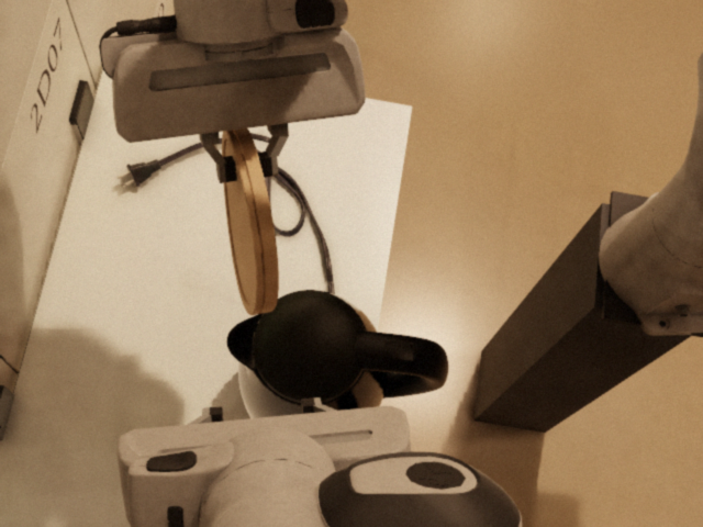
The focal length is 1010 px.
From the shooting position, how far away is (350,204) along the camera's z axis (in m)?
1.25

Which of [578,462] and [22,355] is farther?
[578,462]

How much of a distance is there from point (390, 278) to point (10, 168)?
3.602 feet

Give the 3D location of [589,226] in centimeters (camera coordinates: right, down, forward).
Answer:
(31.2, -4.8, 132.9)

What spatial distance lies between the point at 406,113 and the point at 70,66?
418mm

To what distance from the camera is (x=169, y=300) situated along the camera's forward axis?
1194 mm

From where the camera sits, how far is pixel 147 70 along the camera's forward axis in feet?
2.52

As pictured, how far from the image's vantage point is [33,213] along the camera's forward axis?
3.704ft

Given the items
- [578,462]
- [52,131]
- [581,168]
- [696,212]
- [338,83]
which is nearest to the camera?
[338,83]

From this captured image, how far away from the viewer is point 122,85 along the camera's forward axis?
2.523ft

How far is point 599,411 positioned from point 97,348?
113.7 cm

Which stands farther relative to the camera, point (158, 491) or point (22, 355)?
point (22, 355)

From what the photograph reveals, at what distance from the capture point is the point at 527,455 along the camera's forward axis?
1936mm

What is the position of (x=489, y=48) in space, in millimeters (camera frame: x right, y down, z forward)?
(303, -473, 2228)

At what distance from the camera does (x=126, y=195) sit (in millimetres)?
1233

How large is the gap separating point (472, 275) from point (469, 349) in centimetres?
15.6

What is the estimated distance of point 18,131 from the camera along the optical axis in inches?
40.58
